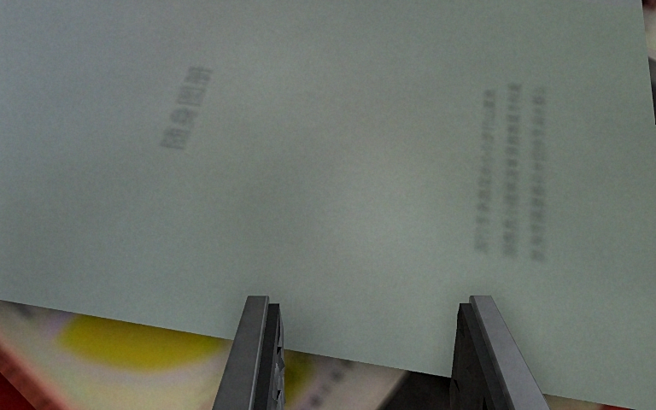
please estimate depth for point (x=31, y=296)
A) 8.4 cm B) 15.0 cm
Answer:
B)
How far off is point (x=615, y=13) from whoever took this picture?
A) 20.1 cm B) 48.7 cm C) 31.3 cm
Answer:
A)
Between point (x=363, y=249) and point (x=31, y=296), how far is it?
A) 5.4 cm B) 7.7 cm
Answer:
B)
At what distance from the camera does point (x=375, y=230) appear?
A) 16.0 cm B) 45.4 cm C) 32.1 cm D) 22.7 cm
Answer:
A)
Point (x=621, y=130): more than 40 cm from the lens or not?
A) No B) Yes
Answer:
A)
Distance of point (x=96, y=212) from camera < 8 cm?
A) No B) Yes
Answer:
A)
